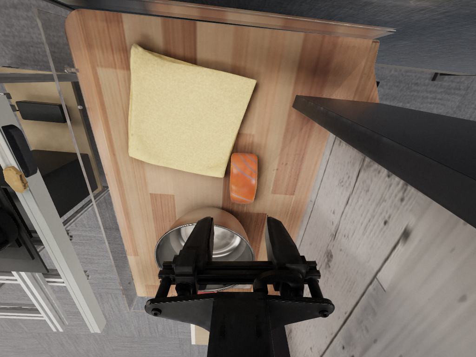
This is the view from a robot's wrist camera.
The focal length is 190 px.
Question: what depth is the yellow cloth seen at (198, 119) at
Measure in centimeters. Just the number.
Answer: 18.4

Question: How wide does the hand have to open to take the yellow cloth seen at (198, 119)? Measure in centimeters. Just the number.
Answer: 10.5

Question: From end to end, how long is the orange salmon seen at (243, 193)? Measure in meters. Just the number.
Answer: 0.057

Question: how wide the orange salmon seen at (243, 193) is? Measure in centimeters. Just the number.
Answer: 2.8

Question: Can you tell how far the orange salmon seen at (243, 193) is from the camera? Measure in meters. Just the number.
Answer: 0.203

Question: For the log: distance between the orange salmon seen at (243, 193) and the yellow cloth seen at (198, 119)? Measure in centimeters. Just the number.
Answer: 8.7

